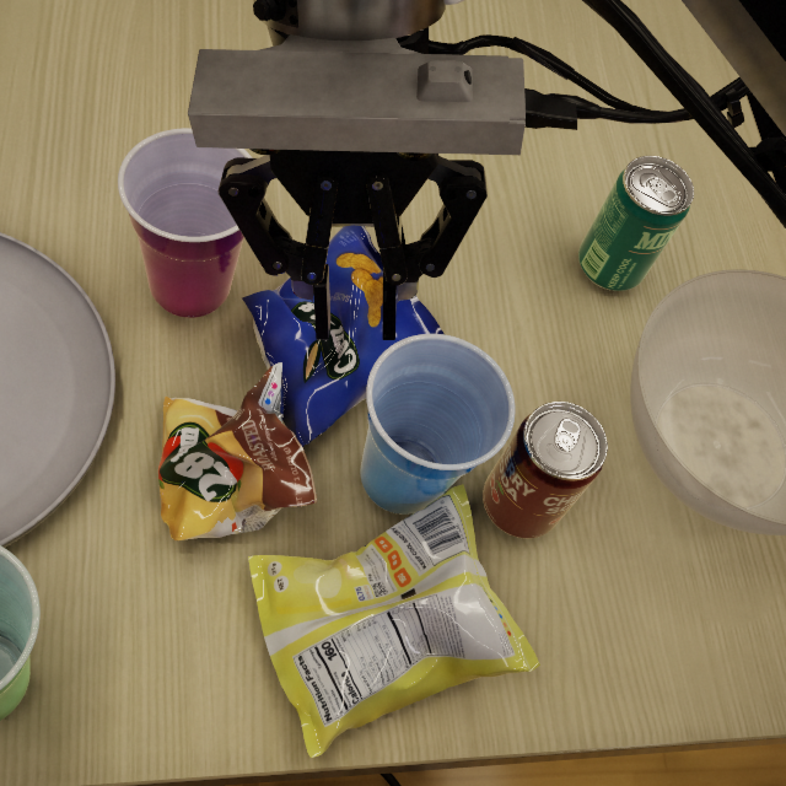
Query: Is it the red soft drink can at x=537, y=457 or the green drink can at x=631, y=221 that's farther from the camera? Answer in JSON.
Result: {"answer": "green drink can"}
Query: The green drink can at x=631, y=221 length in cm? Answer in JSON.
Result: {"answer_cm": 11.0}
Query: The green drink can at x=631, y=221 width in cm? Answer in JSON.
Result: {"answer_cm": 5.6}
Query: For this image, determine the depth of the blue plastic cup at x=440, y=420. Give it in cm. Answer in JSON.
Result: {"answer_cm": 72.9}
Query: Tell me how wide the red soft drink can at x=537, y=457 is. Give it in cm. Answer in JSON.
Result: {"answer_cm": 5.6}
